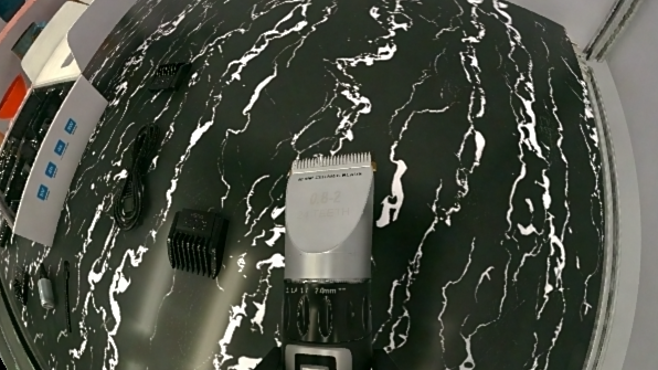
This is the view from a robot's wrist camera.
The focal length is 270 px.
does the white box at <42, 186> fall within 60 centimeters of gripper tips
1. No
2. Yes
2
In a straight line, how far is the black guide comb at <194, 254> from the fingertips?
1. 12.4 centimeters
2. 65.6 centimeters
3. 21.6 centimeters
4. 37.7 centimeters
1
